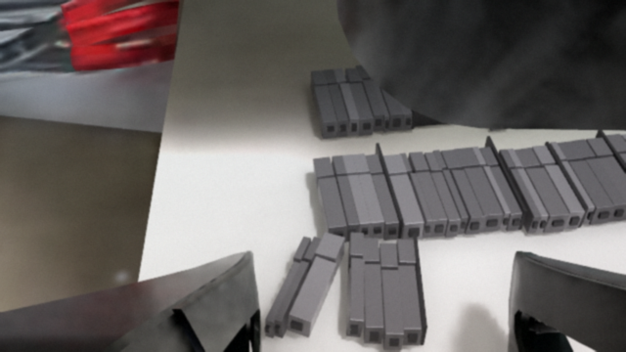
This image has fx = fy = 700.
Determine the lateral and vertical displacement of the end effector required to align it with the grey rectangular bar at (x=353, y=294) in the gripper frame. You'd go 0.004 m left and 0.007 m down.
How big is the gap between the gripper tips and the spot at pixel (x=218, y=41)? Close to 0.114 m.
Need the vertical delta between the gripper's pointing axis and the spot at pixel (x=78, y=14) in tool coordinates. You need 0.009 m up.
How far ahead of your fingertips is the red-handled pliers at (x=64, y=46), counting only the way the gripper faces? 0.280 m forward.
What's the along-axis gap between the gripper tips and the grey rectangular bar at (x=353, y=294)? The grey rectangular bar at (x=353, y=294): 0.008 m.
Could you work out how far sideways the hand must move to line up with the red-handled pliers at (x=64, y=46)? Close to 0.151 m left.
